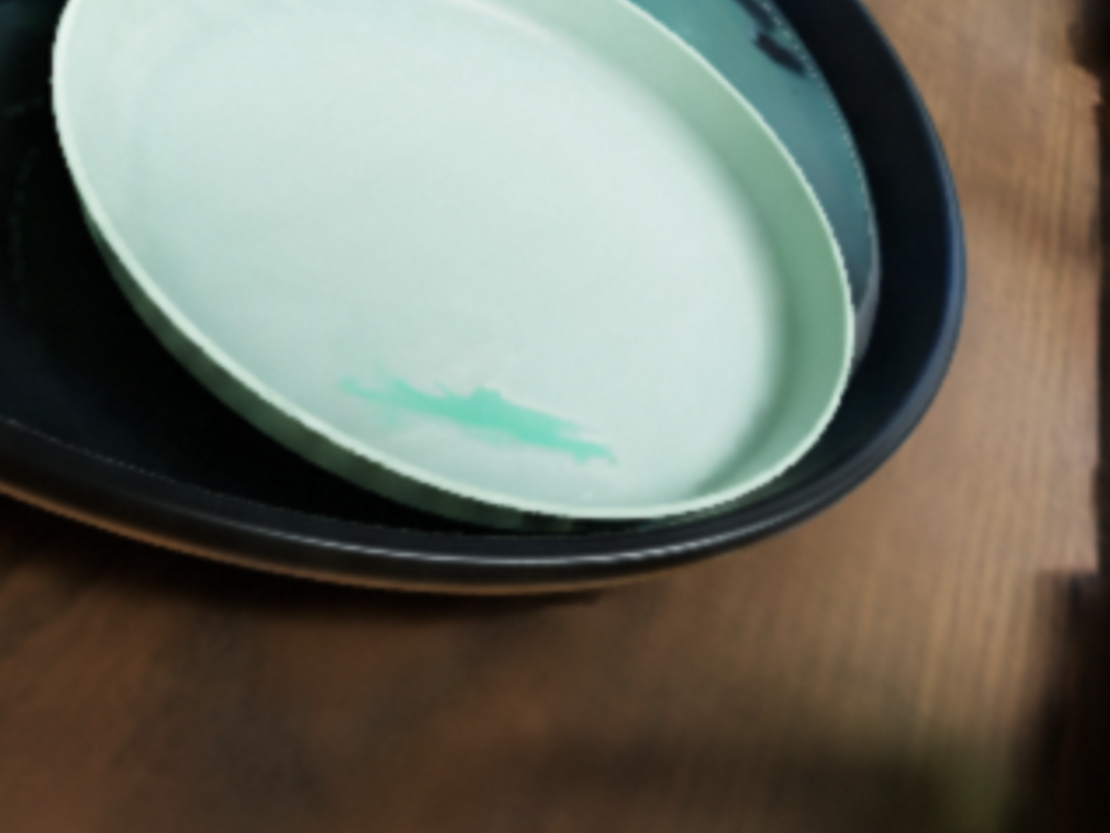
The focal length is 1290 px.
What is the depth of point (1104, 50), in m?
0.60
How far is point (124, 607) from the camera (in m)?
0.21
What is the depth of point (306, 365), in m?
0.25
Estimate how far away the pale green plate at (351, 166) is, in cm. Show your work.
Real size ~ 18.2 cm
Edge pixels: (59, 23), (832, 410)
Size in the image = sqrt((832 - 59)**2 + (410 - 23)**2) = 864 px
Depth = focal length * real size / size in the image = 1290 * 18.2 / 864 = 27.2 cm
